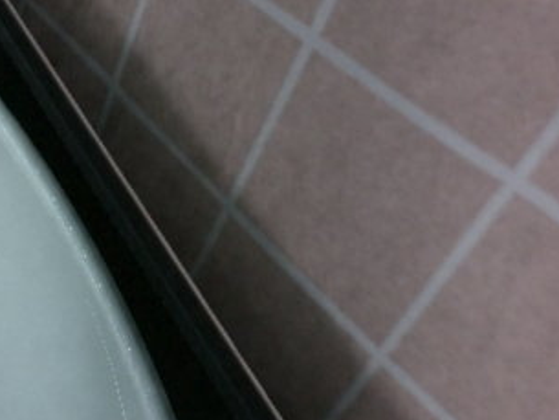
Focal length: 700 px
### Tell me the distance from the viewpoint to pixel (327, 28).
Approx. 13.9 cm.

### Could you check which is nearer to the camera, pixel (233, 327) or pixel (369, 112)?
Pixel (369, 112).

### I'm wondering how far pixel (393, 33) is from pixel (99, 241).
Approx. 9.0 cm.

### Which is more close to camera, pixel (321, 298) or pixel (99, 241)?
Pixel (321, 298).

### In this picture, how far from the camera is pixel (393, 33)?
Approx. 13.1 cm.

